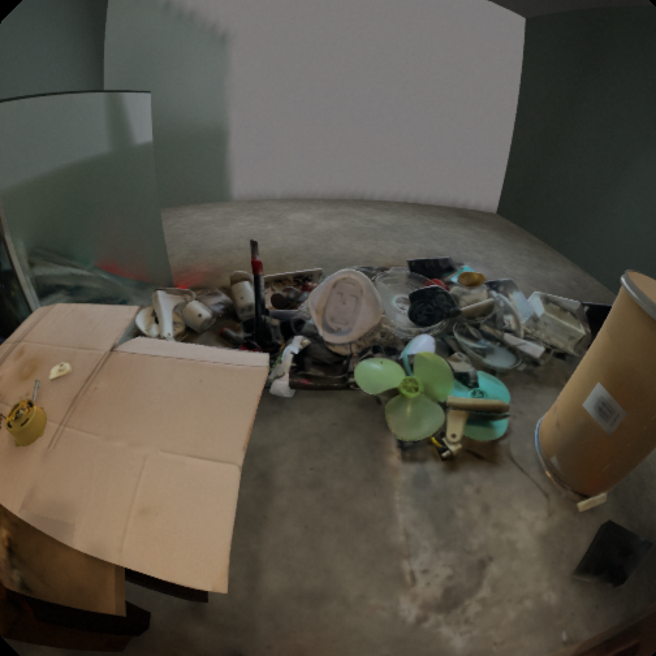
the camera and the gold motor housing at pixel (16, 424) more than 100 mm apart? Write 1 for yes and 0 for no.
1
The cardboard sheet at pixel (125, 427) or the green fan blade at pixel (418, 410): which one is nearer the camera?
the cardboard sheet
how far apart the cardboard sheet at pixel (125, 427) and the pinkish lid at pixel (348, 300)
Answer in mm.
947 mm
Could you check which is nearer to the camera, the pinkish lid at pixel (348, 300) or the cardboard drum at pixel (612, 423)?
the cardboard drum
Give the depth of point (104, 385) relative to the camera. Answer in mm.
443 mm
For this image, is the camera closer to point (99, 379) or not, when compared with point (279, 370)? Write 1 for yes and 0 for no.
1
